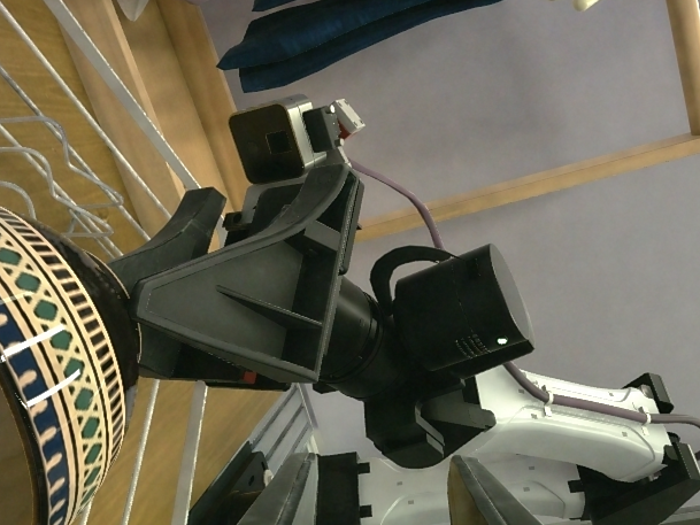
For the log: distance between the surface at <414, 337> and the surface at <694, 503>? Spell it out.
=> seven hundred thirty-six millimetres
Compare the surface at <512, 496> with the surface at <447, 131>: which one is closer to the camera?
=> the surface at <512, 496>
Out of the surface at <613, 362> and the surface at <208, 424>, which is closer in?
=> the surface at <208, 424>
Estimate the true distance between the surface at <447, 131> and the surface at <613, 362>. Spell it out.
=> three hundred eighty-three millimetres
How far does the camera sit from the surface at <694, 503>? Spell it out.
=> eight hundred forty-four millimetres
